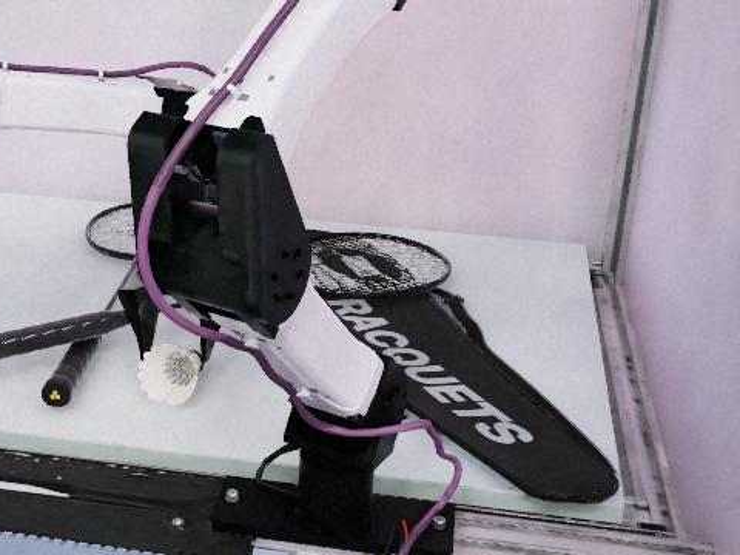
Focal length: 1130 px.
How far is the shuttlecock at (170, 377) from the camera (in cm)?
117.0
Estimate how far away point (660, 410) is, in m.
1.233
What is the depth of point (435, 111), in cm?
161.3
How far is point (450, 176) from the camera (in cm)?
164.3
